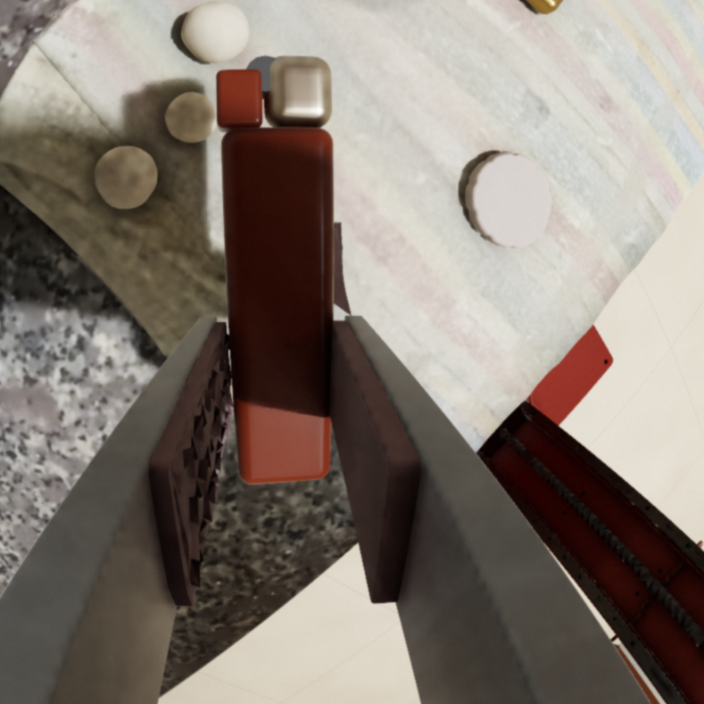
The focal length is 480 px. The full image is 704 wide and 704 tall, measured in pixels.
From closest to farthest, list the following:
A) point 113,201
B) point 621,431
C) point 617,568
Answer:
point 113,201
point 617,568
point 621,431

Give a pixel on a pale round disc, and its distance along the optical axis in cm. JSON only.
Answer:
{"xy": [524, 207], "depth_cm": 14.2}

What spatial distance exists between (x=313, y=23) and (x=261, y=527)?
173 mm

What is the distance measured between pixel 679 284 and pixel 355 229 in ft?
4.864

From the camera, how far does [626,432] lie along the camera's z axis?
52.47 inches

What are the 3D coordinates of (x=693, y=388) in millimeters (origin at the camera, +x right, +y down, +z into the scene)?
(1203, 96, 1372)

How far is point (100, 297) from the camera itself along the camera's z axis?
130mm

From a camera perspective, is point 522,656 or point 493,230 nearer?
point 522,656

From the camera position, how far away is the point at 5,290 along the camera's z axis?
120 millimetres

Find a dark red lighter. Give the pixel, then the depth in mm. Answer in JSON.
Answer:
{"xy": [261, 219], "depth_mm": 79}

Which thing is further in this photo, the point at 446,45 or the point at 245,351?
the point at 446,45

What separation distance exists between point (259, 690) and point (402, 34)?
178.4cm

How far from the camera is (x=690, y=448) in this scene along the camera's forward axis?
4.830 ft

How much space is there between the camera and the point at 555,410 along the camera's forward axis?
892mm

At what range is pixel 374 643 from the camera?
4.483 feet

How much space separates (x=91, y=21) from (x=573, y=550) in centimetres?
70.9

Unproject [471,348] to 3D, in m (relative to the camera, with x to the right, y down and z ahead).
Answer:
(0.041, -0.002, 0.160)

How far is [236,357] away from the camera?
0.284ft

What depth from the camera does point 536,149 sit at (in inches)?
5.63
